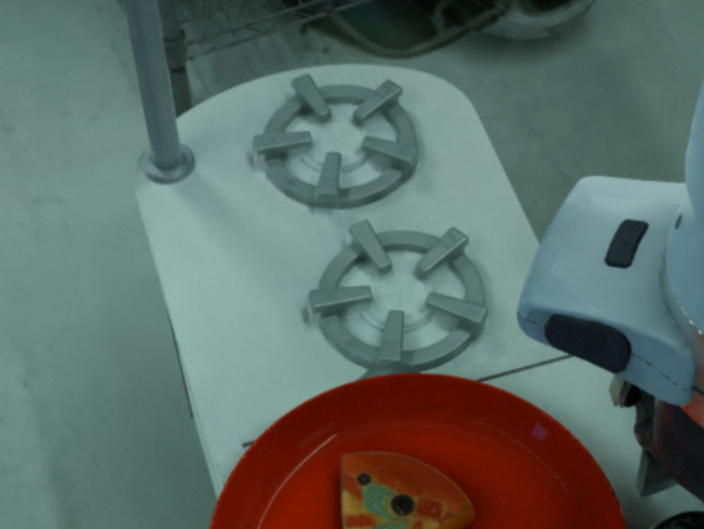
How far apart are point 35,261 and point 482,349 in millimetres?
792

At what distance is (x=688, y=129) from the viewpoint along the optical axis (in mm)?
1958

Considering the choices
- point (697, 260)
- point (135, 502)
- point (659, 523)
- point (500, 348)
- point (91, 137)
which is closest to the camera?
point (697, 260)

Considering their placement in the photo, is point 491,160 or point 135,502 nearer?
point 491,160

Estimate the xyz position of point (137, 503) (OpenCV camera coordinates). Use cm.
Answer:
(-22.2, 24.8, 166.9)

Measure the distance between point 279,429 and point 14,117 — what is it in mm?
1358

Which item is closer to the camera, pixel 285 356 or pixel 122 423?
pixel 285 356

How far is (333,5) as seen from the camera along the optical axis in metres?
2.112

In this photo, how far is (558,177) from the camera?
1.918 meters

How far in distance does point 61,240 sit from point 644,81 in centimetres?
74.2

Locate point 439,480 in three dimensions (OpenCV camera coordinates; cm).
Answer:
(3.9, 9.6, 71.3)

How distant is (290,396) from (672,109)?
0.928 meters

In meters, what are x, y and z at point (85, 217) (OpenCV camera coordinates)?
(-0.316, -0.055, 1.907)

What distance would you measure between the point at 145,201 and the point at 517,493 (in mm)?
674

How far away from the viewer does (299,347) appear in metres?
1.241

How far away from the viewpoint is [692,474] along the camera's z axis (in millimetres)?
571

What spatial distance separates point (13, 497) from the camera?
1.679 m

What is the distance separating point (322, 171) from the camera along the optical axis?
51.87 inches

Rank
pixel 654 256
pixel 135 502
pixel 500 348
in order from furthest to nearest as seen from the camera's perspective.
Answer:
1. pixel 135 502
2. pixel 500 348
3. pixel 654 256

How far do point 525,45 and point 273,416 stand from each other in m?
0.977

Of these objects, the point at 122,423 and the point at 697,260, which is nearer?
the point at 697,260

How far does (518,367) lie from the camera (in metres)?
0.771

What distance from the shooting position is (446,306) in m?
1.231
